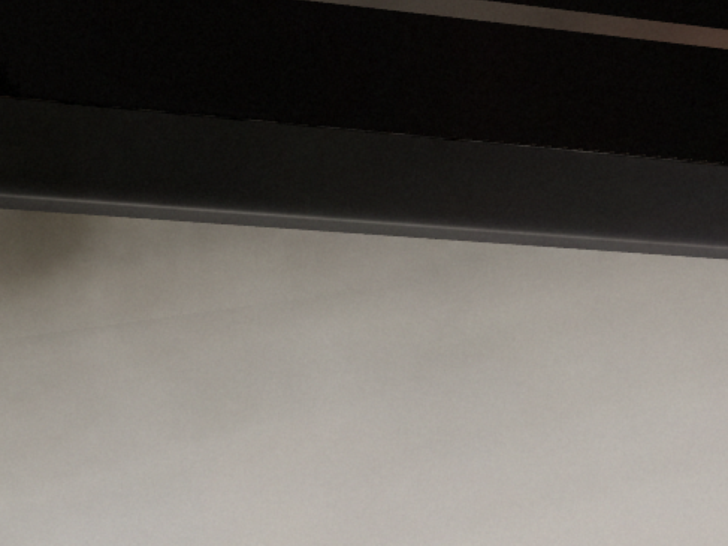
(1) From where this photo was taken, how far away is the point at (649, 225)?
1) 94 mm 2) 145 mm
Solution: 2)
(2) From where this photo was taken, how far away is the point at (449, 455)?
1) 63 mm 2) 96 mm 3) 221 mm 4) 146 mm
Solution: 4)
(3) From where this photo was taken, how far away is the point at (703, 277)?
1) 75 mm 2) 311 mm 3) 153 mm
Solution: 3)
